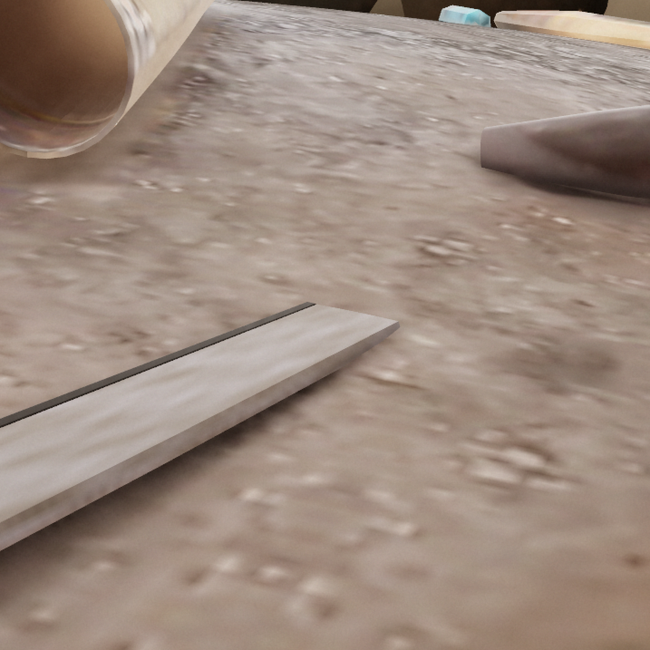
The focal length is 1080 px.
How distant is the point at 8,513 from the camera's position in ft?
0.441

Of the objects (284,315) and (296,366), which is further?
(284,315)

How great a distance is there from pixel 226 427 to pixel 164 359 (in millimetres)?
28

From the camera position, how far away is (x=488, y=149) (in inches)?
14.73

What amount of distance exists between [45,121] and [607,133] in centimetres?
18.0

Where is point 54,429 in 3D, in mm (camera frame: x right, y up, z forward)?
(-40, -15, 162)

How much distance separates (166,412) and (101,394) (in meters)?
0.013

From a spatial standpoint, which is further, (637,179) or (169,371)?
(637,179)

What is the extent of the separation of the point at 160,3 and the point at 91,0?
131 millimetres

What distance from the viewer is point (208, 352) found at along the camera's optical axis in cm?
20.6

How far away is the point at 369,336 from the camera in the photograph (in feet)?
0.740

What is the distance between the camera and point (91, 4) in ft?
1.482

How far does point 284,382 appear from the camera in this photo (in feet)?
0.634

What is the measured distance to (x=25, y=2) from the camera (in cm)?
37.0

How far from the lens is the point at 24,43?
0.363 m

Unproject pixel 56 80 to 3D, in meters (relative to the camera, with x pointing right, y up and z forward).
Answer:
(-0.088, 0.080, 0.367)

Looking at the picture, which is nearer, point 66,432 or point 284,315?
point 66,432
